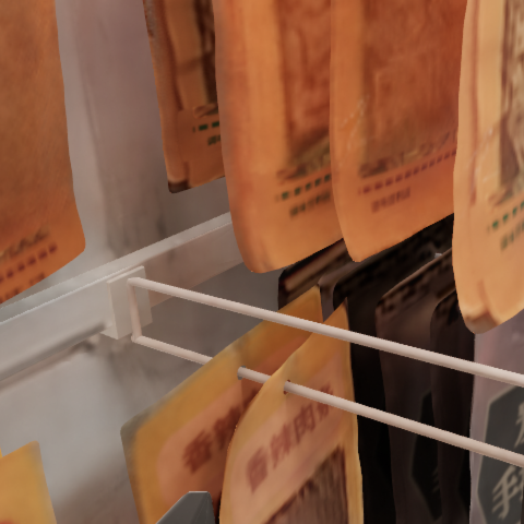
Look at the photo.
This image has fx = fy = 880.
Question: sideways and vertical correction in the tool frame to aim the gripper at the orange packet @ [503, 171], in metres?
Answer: Go 0.052 metres to the right and 0.052 metres down.

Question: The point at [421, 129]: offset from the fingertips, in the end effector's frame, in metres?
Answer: In the end effector's frame, the offset from the fingertips to the point at [421, 129] is 0.024 metres to the right, 0.057 metres down and 0.298 metres forward.

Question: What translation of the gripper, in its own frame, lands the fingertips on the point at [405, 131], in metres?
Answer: In the gripper's frame, the offset from the fingertips to the point at [405, 131] is 0.016 metres to the right, 0.055 metres down and 0.289 metres forward.

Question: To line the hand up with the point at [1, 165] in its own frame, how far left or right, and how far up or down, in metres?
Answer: To center the point at [1, 165] on the tool axis, the gripper moves 0.147 metres to the left and 0.053 metres down.

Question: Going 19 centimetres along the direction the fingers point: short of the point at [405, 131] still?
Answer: yes

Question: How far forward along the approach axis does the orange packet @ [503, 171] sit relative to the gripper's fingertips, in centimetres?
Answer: Roughly 23.5 centimetres.

